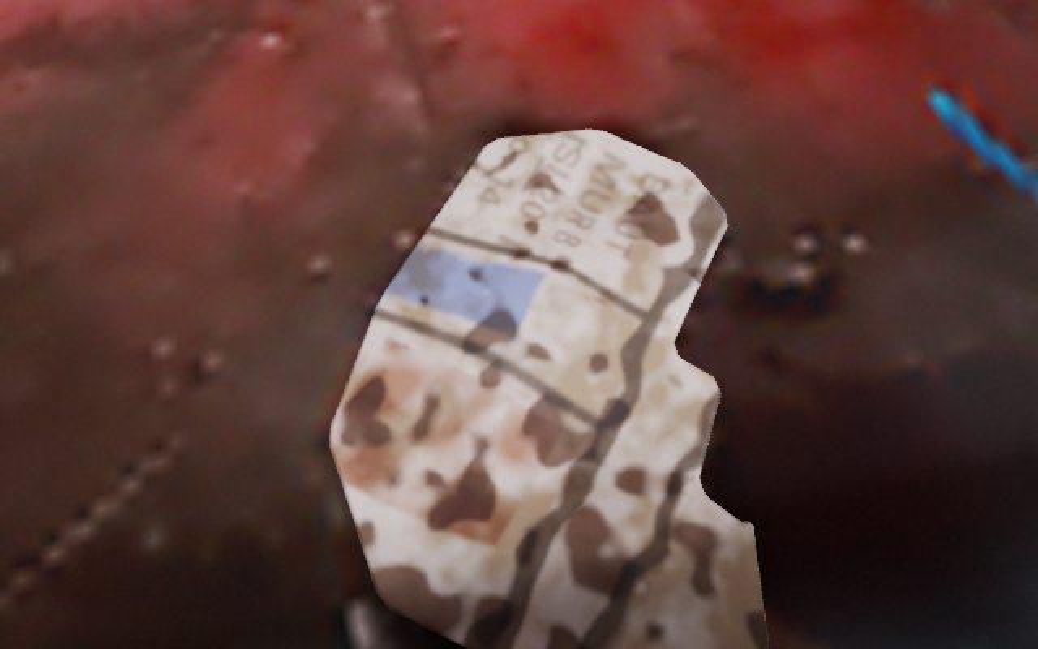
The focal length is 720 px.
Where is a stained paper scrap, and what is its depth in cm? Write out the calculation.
Pixel: (561, 257)
Opposite edges: (330, 423), (716, 384)
Span in pixels = sqrt((716 - 330)^2 + (423 - 384)^2) = 388 px
Real span: about 7.4 cm
Depth = focal length * real span / span in pixels = 720 * 7.4 / 388 = 13.7 cm
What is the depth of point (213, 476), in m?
0.141
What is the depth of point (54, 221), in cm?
16.1
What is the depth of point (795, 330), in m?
0.145
